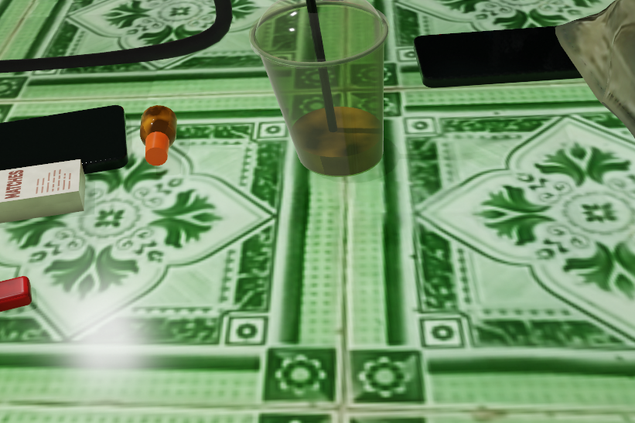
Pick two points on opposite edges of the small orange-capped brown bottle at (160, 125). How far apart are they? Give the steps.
Actual span ~ 3.5 cm
Edge pixels: (140, 124), (176, 127)
Apparent span = sqrt((176 - 140)**2 + (127 - 124)**2) = 36 px
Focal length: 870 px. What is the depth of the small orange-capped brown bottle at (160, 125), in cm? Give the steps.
Distance = focal length * actual span / apparent span = 870 * 3.5 / 36 = 84.6 cm
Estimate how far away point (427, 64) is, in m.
0.94
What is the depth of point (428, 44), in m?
0.98
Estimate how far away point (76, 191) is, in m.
0.80
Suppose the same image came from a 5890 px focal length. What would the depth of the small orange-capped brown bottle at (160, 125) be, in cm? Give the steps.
Distance = focal length * actual span / apparent span = 5890 * 3.5 / 36 = 572.6 cm
